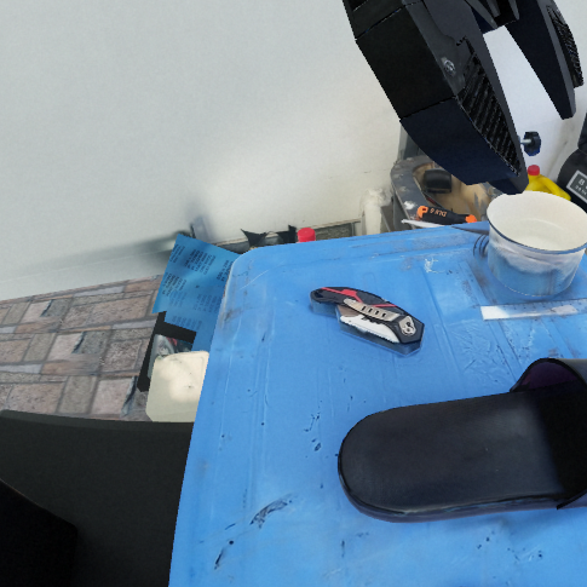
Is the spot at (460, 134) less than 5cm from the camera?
No.
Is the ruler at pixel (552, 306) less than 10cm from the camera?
No.
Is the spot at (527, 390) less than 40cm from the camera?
Yes.
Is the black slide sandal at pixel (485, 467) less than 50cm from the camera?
Yes.
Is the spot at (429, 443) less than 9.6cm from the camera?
No.
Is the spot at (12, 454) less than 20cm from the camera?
No.
